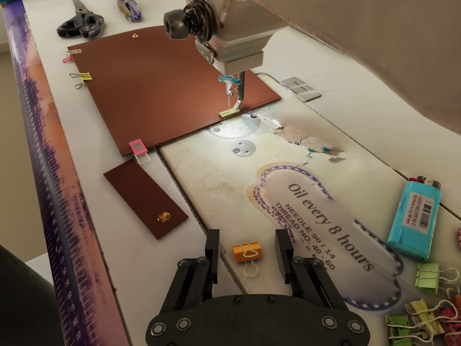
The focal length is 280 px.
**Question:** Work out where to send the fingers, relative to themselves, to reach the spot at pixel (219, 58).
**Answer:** 0.8 in to the left, 4.1 in up and 4.0 in forward

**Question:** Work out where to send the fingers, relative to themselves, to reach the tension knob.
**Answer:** 1.8 in to the left, 5.0 in up and 1.9 in forward

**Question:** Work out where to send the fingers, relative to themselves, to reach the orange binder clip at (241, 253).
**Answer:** 0.2 in to the left, 0.6 in down and 0.2 in forward

